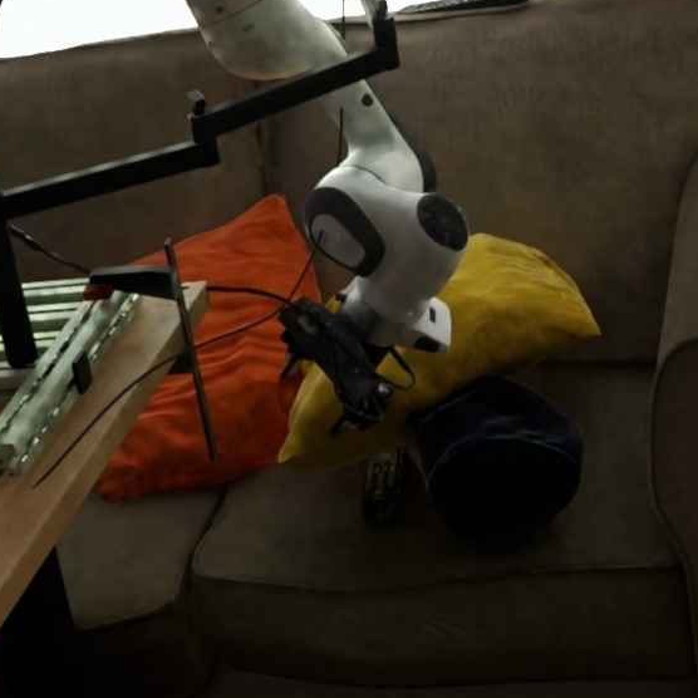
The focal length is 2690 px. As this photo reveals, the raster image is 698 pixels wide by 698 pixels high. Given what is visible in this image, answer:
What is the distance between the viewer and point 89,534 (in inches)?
131.33

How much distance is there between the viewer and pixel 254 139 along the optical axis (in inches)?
144.30

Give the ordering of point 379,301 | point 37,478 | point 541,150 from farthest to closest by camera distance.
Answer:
point 541,150 > point 379,301 > point 37,478

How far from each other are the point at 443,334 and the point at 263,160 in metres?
0.726

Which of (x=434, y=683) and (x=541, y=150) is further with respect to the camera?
(x=541, y=150)

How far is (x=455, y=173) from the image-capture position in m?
3.543

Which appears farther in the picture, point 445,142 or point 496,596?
point 445,142

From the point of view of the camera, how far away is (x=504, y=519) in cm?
308.3

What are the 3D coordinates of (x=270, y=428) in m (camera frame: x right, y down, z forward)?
(-0.100, 0.102, 3.427)

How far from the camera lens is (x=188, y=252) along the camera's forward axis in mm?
3581

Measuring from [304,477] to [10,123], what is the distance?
2.365 feet

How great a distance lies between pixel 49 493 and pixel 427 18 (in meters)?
1.284

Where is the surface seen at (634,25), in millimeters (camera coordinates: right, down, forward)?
(371, -420, 3494)

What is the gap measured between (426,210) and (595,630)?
21.60 inches

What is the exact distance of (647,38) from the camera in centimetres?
348.7

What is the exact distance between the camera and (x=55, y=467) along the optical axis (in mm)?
2559

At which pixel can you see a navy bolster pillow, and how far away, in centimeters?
(491, 437), 306.0 centimeters

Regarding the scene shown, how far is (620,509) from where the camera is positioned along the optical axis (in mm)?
3176
